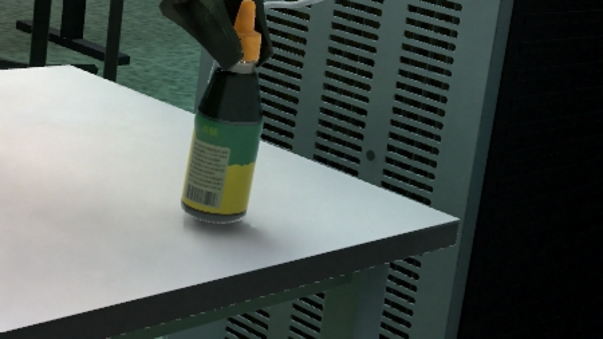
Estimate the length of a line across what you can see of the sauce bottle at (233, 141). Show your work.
Real size ~ 5.4 cm
Edges: (191, 134), (258, 145)
Apparent size = sqrt((258 - 191)**2 + (145 - 134)**2) = 68 px
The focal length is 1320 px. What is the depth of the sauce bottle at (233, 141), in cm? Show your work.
Depth = focal length * real size / apparent size = 1320 * 5.4 / 68 = 104.8 cm
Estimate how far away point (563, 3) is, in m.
1.41
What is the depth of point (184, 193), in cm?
107.0
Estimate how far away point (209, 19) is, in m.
1.04
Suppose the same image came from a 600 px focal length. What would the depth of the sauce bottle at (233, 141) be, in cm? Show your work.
Depth = focal length * real size / apparent size = 600 * 5.4 / 68 = 47.6 cm
